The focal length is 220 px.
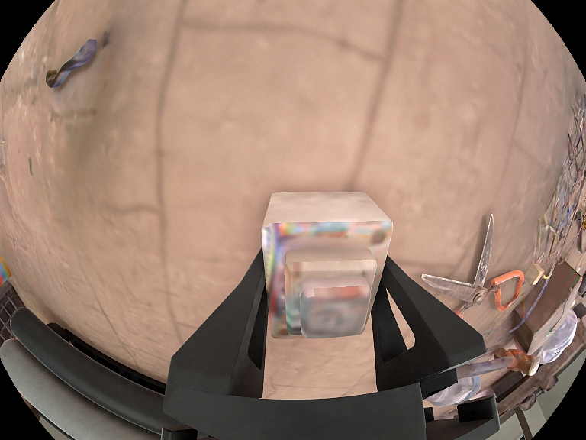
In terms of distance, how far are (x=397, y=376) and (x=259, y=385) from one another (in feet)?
0.202

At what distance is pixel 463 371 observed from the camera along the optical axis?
213 mm

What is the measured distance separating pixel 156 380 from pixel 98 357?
0.444 ft

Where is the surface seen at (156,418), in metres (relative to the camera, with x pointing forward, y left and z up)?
(0.183, 0.194, -0.280)

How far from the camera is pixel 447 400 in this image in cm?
20.1

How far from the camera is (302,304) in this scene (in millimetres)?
78

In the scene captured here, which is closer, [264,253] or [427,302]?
[427,302]

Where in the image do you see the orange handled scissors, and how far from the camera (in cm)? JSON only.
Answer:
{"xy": [471, 296], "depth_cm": 15.2}

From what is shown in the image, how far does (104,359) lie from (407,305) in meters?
0.499

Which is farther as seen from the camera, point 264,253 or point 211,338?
point 264,253

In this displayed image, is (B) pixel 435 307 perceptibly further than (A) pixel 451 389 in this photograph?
No

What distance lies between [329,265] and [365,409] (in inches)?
2.03

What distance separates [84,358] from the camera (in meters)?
0.193

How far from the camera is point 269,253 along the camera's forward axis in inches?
3.56

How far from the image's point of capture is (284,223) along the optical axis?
8.5cm

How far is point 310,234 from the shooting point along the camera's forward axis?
86 millimetres

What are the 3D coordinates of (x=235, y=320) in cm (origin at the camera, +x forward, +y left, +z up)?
(6.4, 1.8, -3.2)

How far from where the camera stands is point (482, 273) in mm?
145
